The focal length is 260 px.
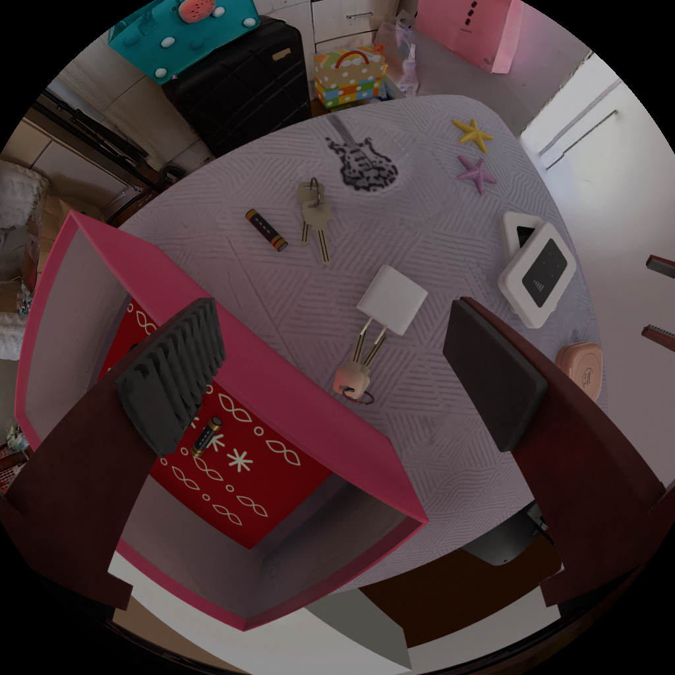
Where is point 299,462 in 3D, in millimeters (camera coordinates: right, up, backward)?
(-31, -104, -202)

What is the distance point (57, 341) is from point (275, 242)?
210 millimetres

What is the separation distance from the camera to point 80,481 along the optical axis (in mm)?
21

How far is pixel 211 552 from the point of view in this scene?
0.557 feet

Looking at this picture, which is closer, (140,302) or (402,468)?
(140,302)

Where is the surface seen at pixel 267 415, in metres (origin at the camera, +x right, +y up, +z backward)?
(-0.028, -0.031, -0.100)

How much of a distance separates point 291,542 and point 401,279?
247 mm

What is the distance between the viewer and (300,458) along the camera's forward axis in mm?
201

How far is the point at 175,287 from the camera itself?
14.7 cm

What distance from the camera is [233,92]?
40.3cm

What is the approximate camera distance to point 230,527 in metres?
0.203

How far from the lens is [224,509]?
0.664 feet

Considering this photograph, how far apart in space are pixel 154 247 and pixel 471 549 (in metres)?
0.915

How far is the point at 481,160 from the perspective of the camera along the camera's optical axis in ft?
0.631

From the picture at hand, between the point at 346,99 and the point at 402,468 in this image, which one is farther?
the point at 346,99

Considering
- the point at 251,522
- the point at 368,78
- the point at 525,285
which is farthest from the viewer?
the point at 368,78

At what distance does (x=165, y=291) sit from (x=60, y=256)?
9.6 cm

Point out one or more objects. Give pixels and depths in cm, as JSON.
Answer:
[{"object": "white pocket wifi router", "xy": [542, 256], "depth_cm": 17.5}, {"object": "white charger plug", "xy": [385, 300], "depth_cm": 18.3}, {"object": "battery", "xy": [202, 440], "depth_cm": 18.9}, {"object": "purple starfish", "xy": [476, 171], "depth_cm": 19.0}, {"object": "gift box", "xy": [362, 69], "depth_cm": 57.2}, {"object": "open pink box", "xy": [352, 542], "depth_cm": 13.1}]
